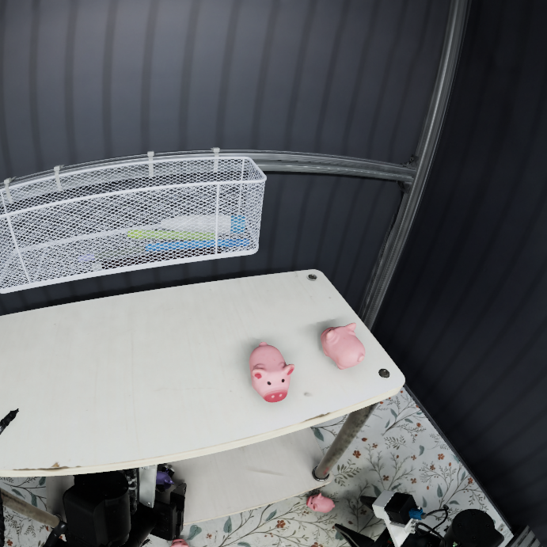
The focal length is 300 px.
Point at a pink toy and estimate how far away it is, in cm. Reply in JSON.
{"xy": [353, 352], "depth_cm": 24.7}
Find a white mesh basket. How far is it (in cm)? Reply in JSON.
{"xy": [107, 271], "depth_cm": 31.5}
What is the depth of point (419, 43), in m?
0.365
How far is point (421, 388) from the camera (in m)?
0.702
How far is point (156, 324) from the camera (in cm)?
27.1
